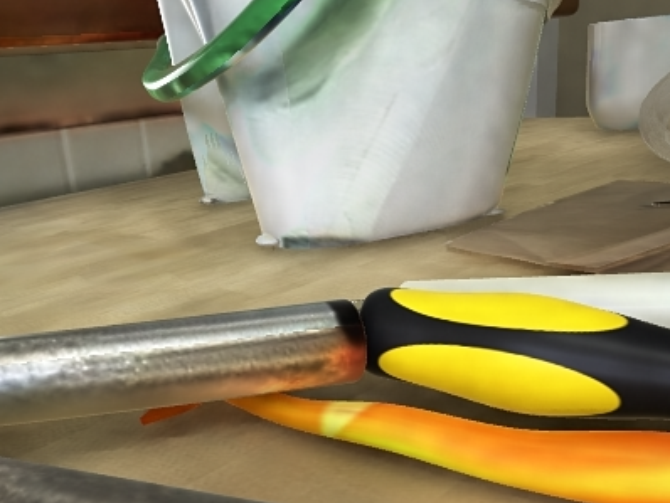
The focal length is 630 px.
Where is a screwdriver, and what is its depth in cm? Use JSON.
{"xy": [462, 342], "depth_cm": 14.2}
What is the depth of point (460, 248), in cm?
27.4
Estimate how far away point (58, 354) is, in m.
0.137
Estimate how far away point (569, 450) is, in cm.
11.4
